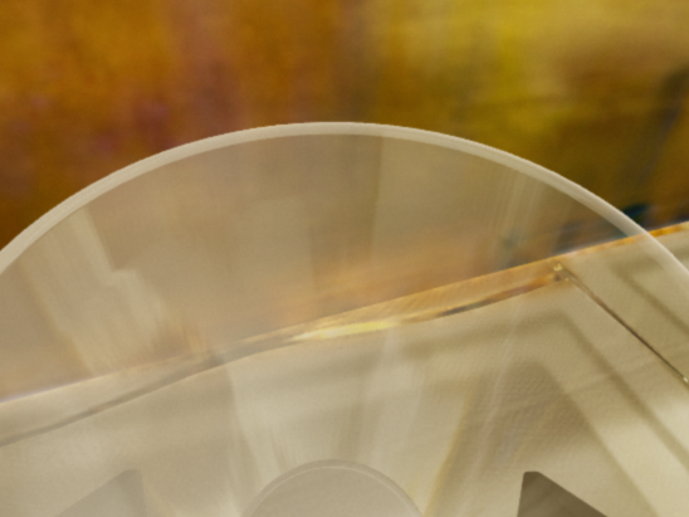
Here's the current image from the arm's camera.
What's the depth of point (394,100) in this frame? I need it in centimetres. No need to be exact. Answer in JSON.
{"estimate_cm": 19}
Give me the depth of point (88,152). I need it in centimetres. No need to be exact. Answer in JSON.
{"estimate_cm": 16}
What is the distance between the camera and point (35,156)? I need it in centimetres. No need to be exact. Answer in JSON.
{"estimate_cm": 15}
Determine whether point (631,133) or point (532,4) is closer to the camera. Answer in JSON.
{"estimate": "point (532,4)"}
